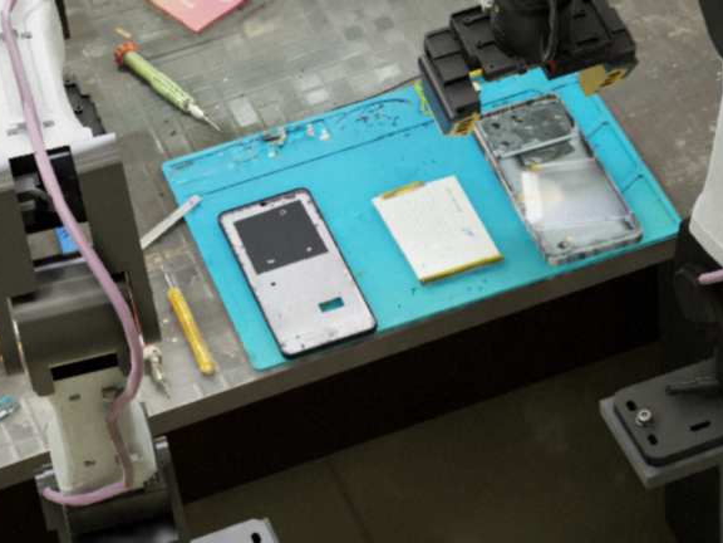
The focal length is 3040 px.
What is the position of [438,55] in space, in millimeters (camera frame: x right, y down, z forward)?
(55, -154, 2169)

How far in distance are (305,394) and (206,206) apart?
0.901m

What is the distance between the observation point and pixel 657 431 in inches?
82.63

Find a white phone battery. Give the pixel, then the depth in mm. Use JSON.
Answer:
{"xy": [414, 216], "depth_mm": 2277}

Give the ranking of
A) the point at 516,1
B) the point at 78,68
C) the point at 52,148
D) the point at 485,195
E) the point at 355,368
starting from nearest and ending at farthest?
the point at 52,148, the point at 516,1, the point at 485,195, the point at 78,68, the point at 355,368

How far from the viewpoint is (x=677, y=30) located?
2.413 meters

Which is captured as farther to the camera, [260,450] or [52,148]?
[260,450]

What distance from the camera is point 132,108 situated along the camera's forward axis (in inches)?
94.73

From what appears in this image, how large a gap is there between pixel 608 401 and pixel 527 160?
253mm

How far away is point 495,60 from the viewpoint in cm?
215.1

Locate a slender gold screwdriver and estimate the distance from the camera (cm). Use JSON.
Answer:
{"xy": [183, 317], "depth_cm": 222.0}

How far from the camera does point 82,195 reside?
5.560 feet

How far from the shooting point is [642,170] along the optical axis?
2.297m

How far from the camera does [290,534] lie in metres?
3.197

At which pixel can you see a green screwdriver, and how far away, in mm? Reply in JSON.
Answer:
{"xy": [182, 99], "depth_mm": 2390}

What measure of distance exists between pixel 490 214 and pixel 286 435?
0.987 m

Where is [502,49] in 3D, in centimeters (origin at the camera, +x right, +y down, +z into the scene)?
(10.0, -15.7, 215.2)

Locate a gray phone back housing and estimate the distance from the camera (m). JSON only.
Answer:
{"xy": [530, 133], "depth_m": 2.330}

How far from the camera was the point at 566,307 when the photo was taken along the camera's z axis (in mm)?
3256

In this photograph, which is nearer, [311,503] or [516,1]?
[516,1]

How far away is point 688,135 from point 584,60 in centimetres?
19.2
